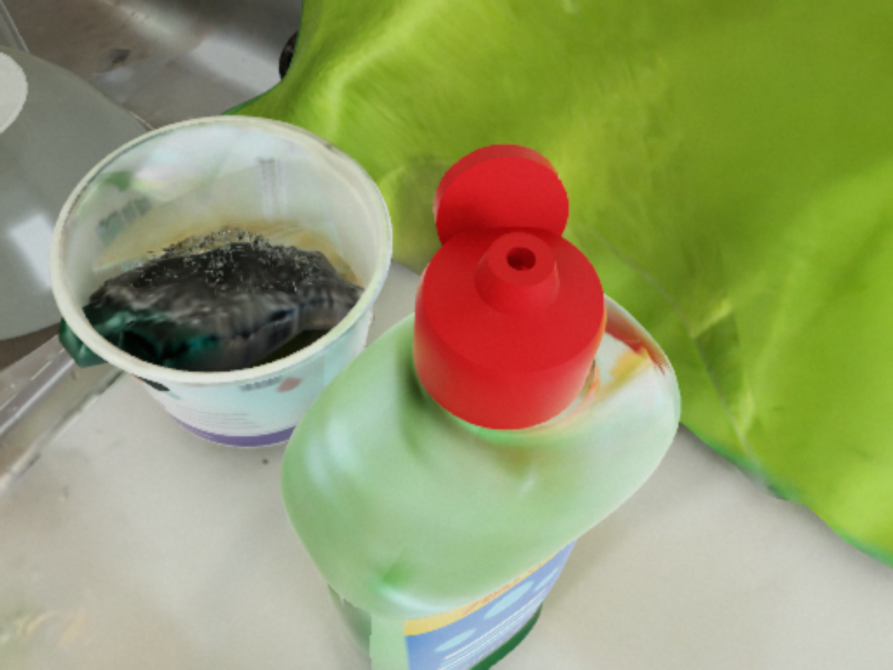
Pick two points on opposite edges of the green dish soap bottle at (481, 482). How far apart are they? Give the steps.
Real size ≈ 5.3 cm
Endpoints: (339, 373), (570, 551)
Apparent size = √((570 − 339)² + (551 − 373)²) = 292 px
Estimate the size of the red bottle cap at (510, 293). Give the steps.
Real size ≈ 4.1 cm
Endpoints: (510, 145), (510, 428)
Apparent size = 428 − 145 = 283 px
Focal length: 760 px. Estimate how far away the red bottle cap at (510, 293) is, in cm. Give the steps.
Distance from the camera = focal length × real size ÷ apparent size = 760 × 4.1 ÷ 283 = 11.0 cm
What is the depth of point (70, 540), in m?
0.292
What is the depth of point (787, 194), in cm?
27.4
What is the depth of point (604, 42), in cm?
29.8
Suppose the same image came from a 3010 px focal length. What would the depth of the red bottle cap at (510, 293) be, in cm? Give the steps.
Distance from the camera = focal length × real size ÷ apparent size = 3010 × 4.1 ÷ 283 = 43.6 cm
